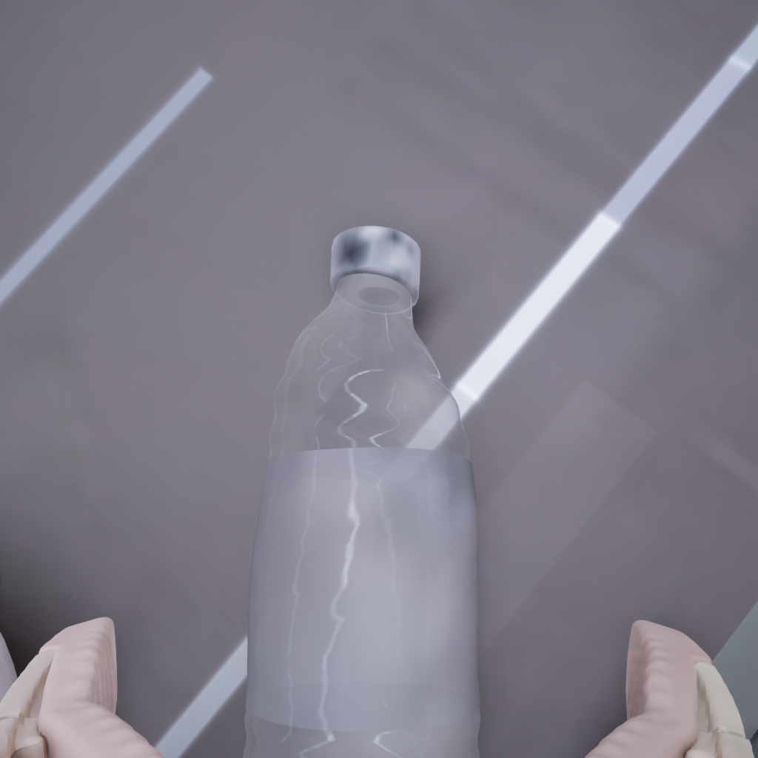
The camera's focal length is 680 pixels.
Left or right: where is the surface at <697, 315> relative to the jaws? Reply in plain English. The lateral correction needed for the surface at <697, 315> is to the right.
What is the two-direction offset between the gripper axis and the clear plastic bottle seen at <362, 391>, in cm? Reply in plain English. The in-plane displacement from the gripper axis to the clear plastic bottle seen at <362, 391> amounts to 0.3 cm left and 6.2 cm up.
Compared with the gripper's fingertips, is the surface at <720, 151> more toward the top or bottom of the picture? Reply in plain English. The surface at <720, 151> is nearer the top of the picture than the gripper's fingertips.
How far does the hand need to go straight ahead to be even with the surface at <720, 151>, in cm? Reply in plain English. Along the gripper's pointing direction, the surface at <720, 151> lies ahead of the fingertips by 9.9 cm.
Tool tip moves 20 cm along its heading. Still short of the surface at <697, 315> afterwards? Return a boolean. false
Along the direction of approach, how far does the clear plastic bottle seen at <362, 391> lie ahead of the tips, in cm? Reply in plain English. Along the tool axis, the clear plastic bottle seen at <362, 391> sits beyond the tool tip by 1.4 cm.
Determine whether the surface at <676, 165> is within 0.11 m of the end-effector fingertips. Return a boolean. false
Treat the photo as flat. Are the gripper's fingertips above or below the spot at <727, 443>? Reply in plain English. In the photo, the gripper's fingertips are below the spot at <727, 443>.
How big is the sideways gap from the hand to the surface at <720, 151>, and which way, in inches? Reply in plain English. Measured left/right from the fingertips, the surface at <720, 151> sits 5.0 in right.
